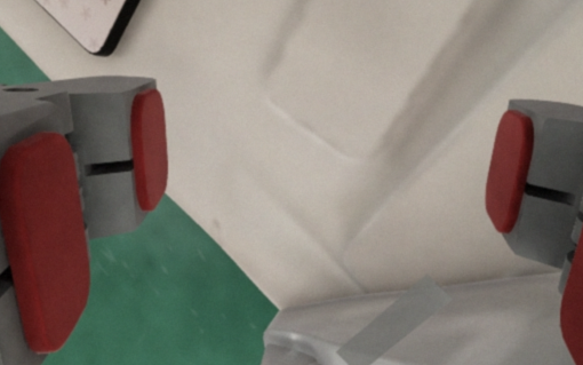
From the viewpoint of this photo, the surface at 476,326 is 0.202 m away.
The actual distance between the surface at 263,360 and the surface at 476,326 is close to 0.122 m.
From where the picture was taken, the surface at 480,351 is about 0.183 m away.
